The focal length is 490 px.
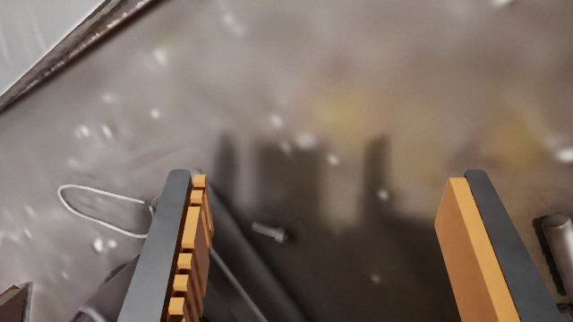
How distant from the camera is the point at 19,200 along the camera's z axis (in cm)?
28.3

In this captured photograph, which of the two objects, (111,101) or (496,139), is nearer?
(496,139)

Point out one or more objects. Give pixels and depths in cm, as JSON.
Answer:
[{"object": "small screw", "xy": [282, 233], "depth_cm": 20.2}]

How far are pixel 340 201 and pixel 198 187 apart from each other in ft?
0.349

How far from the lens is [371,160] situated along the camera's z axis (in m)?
0.177

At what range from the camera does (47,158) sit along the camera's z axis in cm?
25.5

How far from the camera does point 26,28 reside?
19.8 cm

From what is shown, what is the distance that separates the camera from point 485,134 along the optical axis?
156 millimetres

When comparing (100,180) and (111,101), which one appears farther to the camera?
(100,180)

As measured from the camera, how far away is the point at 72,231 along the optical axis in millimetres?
274

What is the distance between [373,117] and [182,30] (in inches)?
3.12

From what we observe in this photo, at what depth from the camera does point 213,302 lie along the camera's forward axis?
0.250 metres

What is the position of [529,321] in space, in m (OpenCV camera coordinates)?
(0.035, 0.023, 0.070)

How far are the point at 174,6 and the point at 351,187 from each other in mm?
94

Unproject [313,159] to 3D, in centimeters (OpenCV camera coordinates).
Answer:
(1.0, -0.1, 18.7)

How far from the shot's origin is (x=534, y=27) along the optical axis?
0.451ft

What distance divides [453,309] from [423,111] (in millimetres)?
81

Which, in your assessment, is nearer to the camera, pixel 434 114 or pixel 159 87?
pixel 434 114
